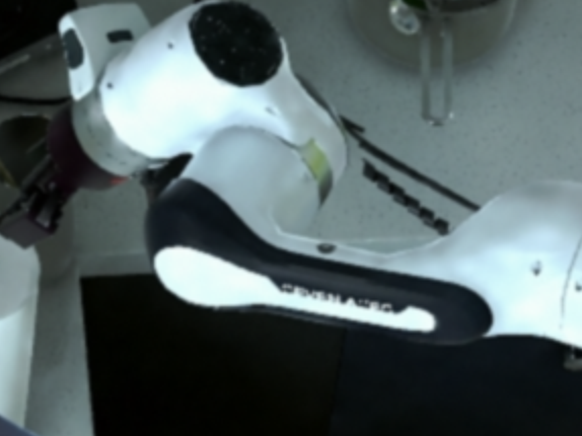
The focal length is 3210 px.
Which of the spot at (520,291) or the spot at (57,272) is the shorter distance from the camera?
spot at (520,291)

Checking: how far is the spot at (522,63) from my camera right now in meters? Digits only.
3.07

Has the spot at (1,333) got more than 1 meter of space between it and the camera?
yes

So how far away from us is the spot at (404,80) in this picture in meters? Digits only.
3.05

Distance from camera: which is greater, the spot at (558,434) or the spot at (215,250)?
spot at (558,434)

